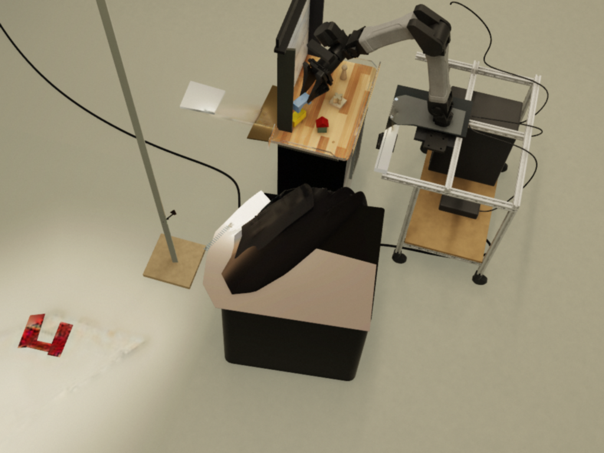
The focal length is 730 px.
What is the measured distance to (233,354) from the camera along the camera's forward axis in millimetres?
2406

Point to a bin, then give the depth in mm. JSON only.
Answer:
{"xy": [318, 337], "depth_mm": 2160}

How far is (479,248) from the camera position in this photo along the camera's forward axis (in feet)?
8.330

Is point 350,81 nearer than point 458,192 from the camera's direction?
No

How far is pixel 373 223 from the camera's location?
2213 mm

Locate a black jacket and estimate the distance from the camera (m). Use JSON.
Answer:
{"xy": [263, 245], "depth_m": 2.127}

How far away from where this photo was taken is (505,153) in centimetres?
248.9

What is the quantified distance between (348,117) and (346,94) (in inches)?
3.78

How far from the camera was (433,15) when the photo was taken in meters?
2.028

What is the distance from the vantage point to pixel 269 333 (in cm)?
219.2

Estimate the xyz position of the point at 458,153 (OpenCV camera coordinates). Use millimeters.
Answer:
(489, -228, 2273)

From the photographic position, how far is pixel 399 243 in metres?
2.578

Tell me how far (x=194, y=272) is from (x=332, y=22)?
3.369ft

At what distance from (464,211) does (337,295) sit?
72.5cm

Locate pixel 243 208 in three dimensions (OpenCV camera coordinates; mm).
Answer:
(-180, -55, 2223)

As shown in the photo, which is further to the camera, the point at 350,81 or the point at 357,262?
the point at 350,81

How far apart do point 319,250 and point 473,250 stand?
66.3 cm

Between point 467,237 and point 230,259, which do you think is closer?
point 230,259

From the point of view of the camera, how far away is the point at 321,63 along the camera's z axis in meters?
2.207
